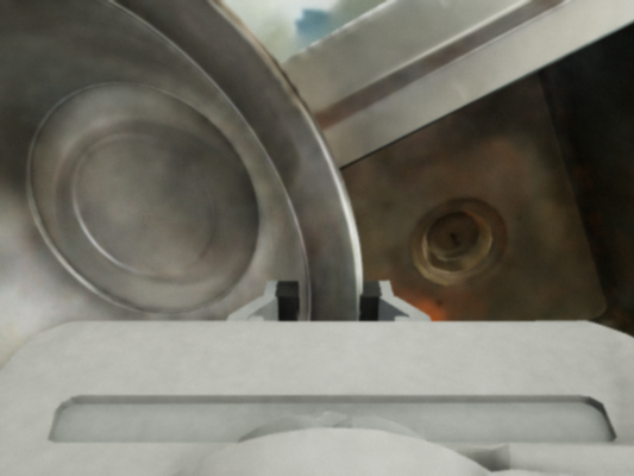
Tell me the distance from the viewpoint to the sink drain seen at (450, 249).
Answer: It's 564 mm away.
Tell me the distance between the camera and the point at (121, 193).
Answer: Roughly 297 mm from the viewpoint.
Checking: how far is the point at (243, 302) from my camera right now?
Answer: The point at (243, 302) sits about 305 mm away.
